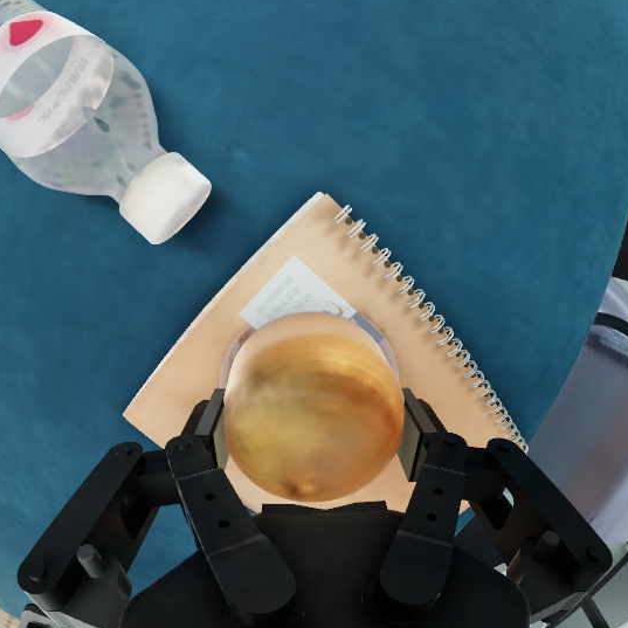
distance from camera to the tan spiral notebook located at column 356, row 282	5.8 inches
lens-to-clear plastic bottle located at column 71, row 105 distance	2.9 inches
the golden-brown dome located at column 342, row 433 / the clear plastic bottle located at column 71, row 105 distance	5.6 inches
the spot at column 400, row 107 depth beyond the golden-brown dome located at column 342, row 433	1.0 inches
